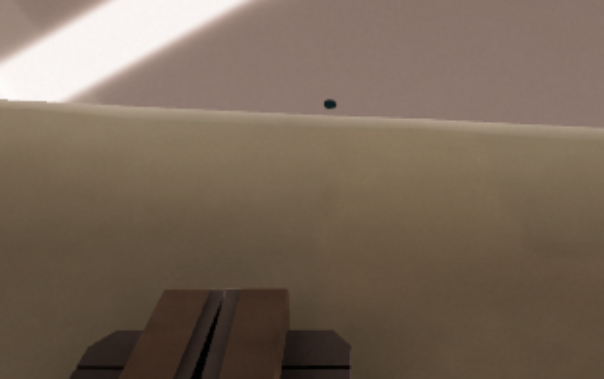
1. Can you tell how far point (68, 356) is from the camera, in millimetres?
167 millimetres.
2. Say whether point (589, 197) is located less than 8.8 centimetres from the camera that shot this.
No.
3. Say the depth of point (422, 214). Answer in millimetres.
190 millimetres.
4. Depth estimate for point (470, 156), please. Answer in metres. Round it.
0.20 metres.
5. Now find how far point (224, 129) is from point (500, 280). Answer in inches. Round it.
2 inches.
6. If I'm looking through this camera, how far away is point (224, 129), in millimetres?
212 millimetres.
